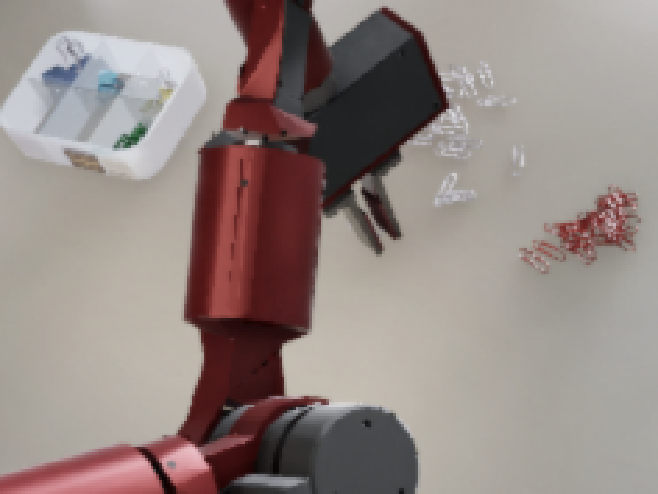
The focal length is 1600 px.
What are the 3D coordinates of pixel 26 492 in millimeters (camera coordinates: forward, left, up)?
(716, 135, -109)

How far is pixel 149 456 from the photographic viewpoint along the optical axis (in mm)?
765

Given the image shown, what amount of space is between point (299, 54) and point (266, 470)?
0.252m

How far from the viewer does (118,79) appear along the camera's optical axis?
1328mm

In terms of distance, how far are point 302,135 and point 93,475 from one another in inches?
9.75

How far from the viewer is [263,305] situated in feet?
2.795

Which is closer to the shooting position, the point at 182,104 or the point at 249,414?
the point at 249,414

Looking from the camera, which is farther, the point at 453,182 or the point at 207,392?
the point at 453,182

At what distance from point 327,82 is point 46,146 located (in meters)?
0.360

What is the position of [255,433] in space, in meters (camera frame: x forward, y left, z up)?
(0.796, 0.037, -0.093)

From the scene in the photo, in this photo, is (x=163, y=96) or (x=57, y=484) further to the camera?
(x=163, y=96)

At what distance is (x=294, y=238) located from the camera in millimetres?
864

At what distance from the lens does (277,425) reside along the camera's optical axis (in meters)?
0.799

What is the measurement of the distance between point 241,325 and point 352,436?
4.97 inches

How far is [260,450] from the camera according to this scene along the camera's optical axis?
79.6cm

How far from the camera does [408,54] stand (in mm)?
1043

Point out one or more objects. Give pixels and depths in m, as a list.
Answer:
- white compartment organizer [96, 118]: 1.340 m

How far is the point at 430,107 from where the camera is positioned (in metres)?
1.082
